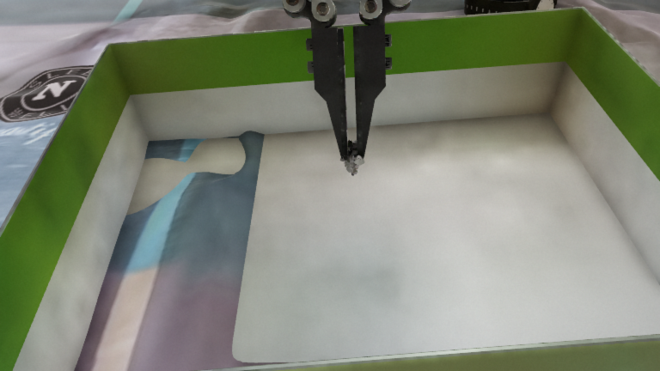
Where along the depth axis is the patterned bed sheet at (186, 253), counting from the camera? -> around 25 centimeters
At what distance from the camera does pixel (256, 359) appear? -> around 21 centimeters
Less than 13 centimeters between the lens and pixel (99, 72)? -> nope
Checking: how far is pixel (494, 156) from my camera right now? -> around 30 centimeters
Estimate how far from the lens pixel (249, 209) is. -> around 27 centimeters
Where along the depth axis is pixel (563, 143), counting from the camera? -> around 30 centimeters
